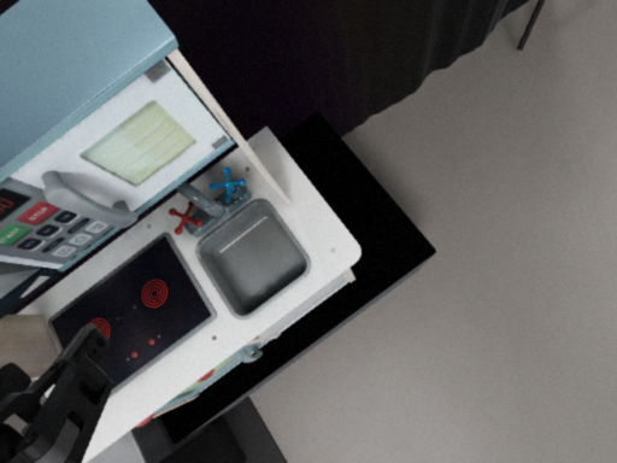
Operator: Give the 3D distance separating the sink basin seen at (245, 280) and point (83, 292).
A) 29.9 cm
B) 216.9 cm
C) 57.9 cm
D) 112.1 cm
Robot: A) 29.9 cm
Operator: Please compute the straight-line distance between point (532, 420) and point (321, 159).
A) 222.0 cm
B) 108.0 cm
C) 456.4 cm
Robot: B) 108.0 cm
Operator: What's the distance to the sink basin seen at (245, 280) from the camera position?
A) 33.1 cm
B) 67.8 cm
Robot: B) 67.8 cm
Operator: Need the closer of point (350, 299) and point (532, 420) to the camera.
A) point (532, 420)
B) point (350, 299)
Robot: B) point (350, 299)
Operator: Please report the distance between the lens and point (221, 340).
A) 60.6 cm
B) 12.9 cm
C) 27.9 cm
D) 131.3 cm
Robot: A) 60.6 cm
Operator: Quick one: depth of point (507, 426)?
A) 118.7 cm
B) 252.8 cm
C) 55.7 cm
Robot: A) 118.7 cm
